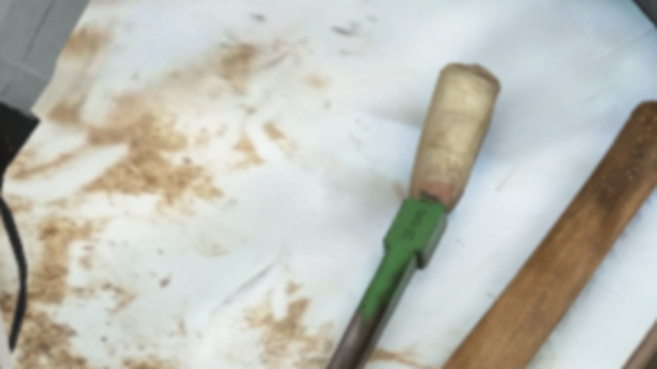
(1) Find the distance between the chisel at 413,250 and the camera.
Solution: 173 cm.
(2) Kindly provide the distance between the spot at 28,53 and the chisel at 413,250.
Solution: 29 cm.
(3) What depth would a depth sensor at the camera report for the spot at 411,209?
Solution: 174 cm.
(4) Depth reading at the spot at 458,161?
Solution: 175 cm.
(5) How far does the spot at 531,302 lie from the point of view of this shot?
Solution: 169 cm.
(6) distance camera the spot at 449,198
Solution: 175 cm.
